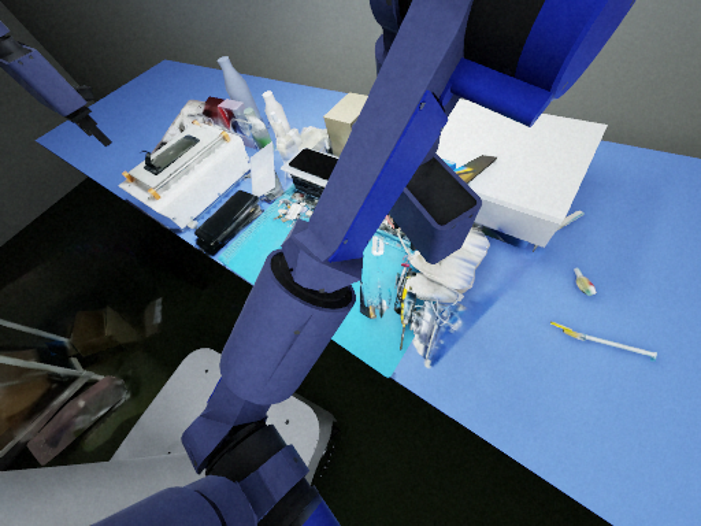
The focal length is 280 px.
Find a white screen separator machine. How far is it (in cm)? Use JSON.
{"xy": [196, 173], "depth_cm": 62.6}
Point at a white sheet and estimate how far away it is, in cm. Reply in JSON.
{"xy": [264, 159], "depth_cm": 69.1}
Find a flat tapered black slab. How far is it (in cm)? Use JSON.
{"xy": [483, 163], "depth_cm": 44.3}
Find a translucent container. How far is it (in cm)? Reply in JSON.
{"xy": [284, 144], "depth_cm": 62.2}
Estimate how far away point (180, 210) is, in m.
0.62
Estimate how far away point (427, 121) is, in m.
0.13
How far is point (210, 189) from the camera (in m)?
0.66
